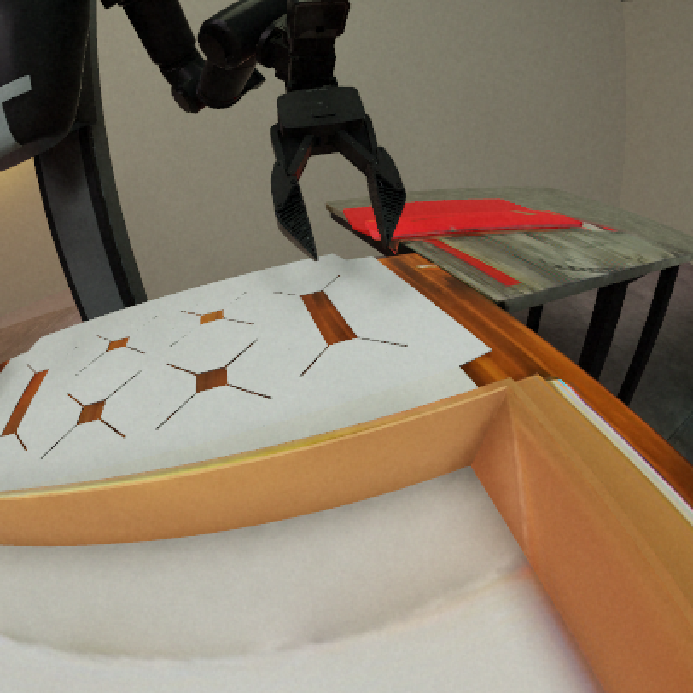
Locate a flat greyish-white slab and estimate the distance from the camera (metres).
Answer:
(584, 410), 0.189 metres

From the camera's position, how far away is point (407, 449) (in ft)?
0.44

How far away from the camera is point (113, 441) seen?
20.7 cm

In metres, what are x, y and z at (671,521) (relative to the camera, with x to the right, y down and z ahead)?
(0.161, 0.088, 0.108)

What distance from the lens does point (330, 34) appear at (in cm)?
22.0

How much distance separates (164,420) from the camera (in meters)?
0.22

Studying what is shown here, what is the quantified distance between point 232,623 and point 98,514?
7.1 cm

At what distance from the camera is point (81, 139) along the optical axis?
1.512ft

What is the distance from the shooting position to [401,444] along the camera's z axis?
0.13 metres

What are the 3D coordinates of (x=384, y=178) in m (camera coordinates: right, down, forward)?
(0.033, -0.151, 0.294)

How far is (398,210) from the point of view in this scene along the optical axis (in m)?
0.30

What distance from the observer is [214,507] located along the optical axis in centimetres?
12.7

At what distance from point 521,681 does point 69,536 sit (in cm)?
20.8

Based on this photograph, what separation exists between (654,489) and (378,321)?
0.25 meters

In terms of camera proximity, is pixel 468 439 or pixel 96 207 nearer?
pixel 468 439

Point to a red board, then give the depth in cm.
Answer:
[487,215], 61.9 cm

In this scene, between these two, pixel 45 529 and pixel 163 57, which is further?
pixel 163 57

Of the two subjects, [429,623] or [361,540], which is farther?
[361,540]

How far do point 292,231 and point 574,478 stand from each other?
265 mm
